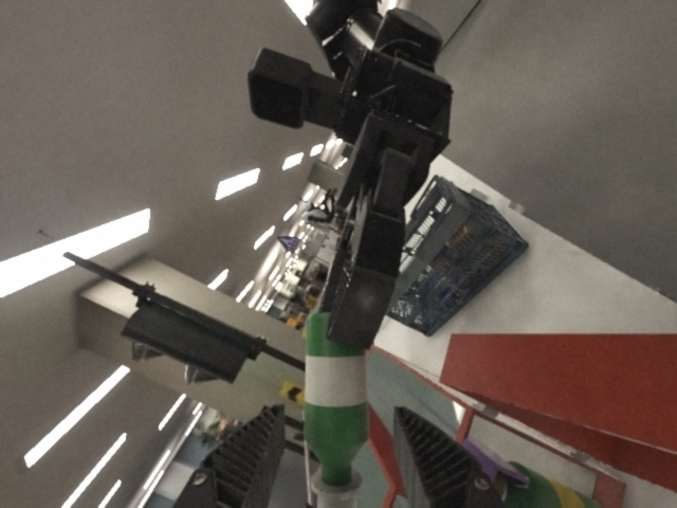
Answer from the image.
Can you tell which is nearer the fingertips, the dark basket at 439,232 or the surface at 515,367?

It's the surface at 515,367.

So is the surface at 419,174 left of the fingers, or right of them?

From what I can see, right.

Please estimate how far the surface at 419,174 lies ahead of the gripper tips along its pointing axis.

5.0 cm from the fingertips.

Measure how far the surface at 421,34 is from the gripper's fingertips.

Around 36.2 cm, I'd say.

